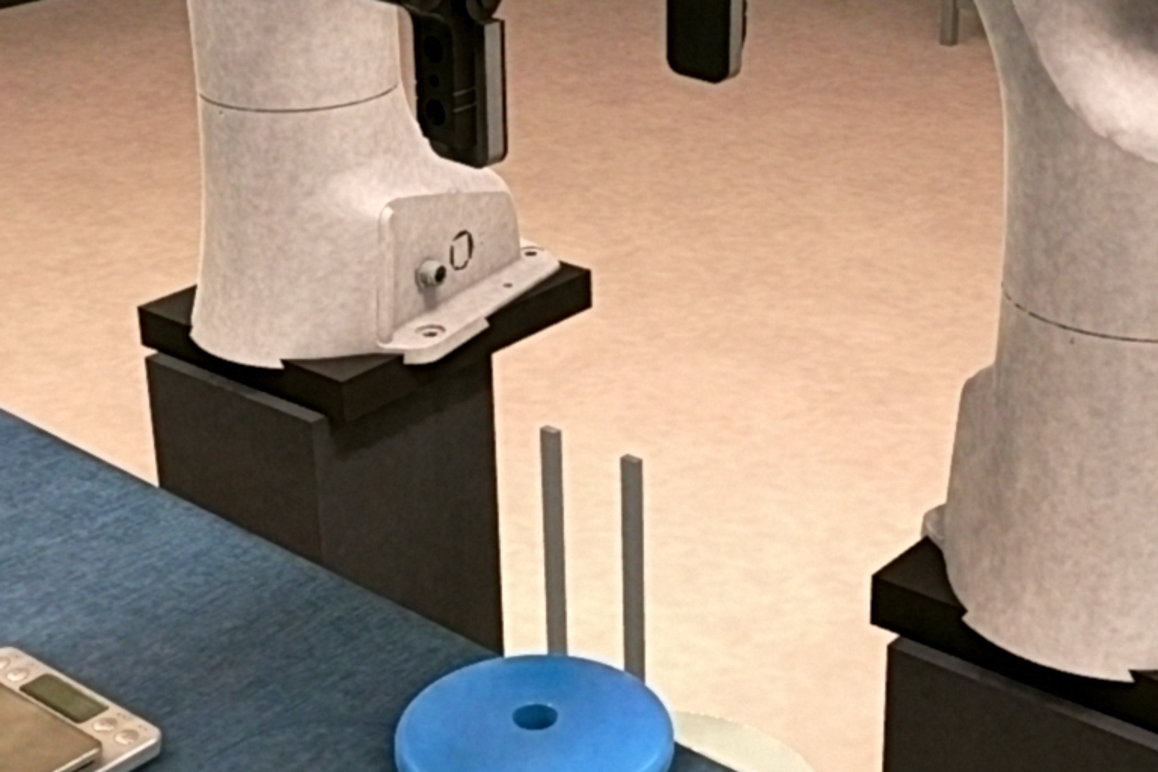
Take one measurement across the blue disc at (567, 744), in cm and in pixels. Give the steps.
Actual size ≈ 10.7 cm
Opposite edges: (395, 744), (673, 744)
Size in the image = 673 - 395 = 278 px
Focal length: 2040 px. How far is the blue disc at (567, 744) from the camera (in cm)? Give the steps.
Depth = focal length · actual size / size in the image = 2040 · 10.7 / 278 = 78.5 cm
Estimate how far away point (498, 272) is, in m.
1.202
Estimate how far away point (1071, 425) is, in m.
0.798
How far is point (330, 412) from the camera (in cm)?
108.7
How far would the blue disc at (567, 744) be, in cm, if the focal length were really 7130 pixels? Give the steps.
Depth = focal length · actual size / size in the image = 7130 · 10.7 / 278 = 274.4 cm
